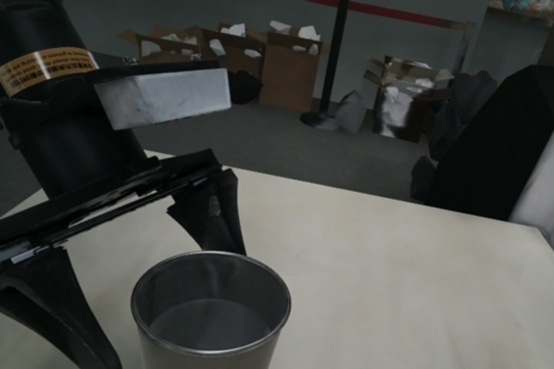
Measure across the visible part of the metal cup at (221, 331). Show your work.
Physical size: about 7.1 cm
Edges: (138, 331), (280, 331)
Apparent size = 280 - 138 = 142 px
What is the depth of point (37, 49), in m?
0.24
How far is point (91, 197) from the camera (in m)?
0.23
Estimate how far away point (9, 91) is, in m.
0.23
